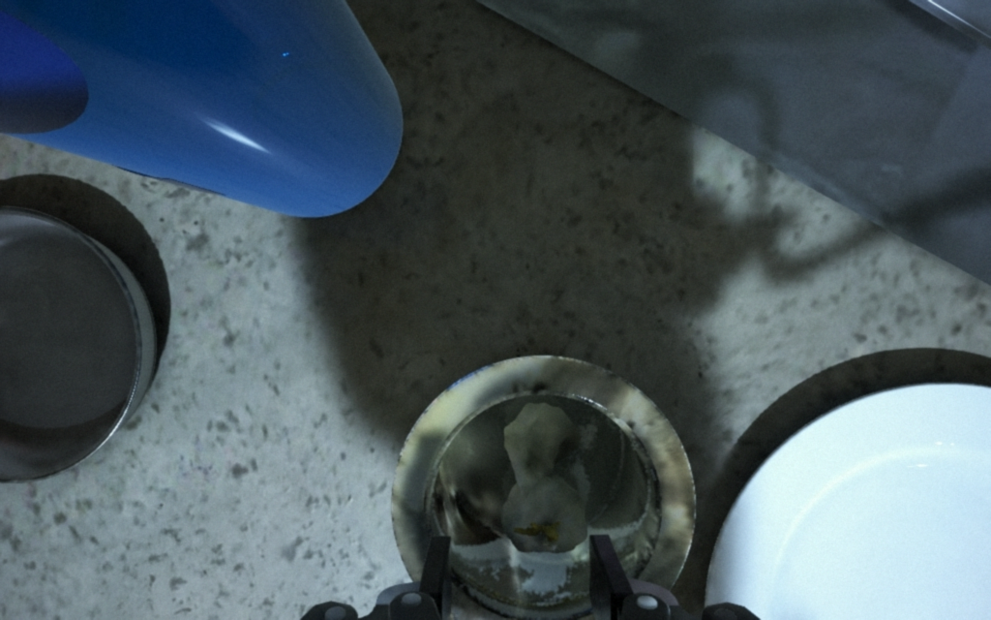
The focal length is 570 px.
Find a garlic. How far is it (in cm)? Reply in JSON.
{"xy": [526, 436], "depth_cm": 27.3}
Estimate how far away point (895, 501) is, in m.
0.287
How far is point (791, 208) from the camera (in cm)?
28.7
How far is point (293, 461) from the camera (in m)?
0.300
